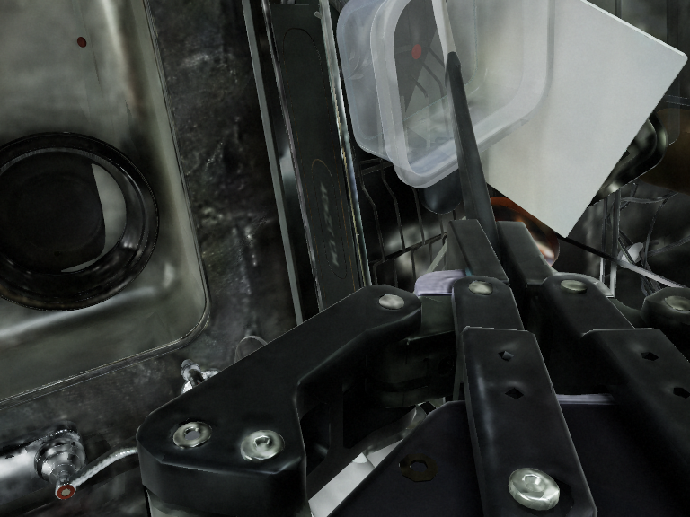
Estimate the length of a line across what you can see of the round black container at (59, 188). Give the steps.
Physical size ~ 18.2 cm
Opposite edges: (79, 133), (79, 309)
Size in the image = 309 - 133 = 176 px
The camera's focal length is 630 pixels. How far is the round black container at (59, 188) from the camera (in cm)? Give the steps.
Distance = focal length * physical size / size in the image = 630 * 18.2 / 176 = 65.1 cm
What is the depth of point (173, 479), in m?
0.08
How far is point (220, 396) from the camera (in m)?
0.09
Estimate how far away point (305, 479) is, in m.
0.08
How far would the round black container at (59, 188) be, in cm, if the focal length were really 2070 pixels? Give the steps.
Distance = focal length * physical size / size in the image = 2070 * 18.2 / 176 = 214.1 cm
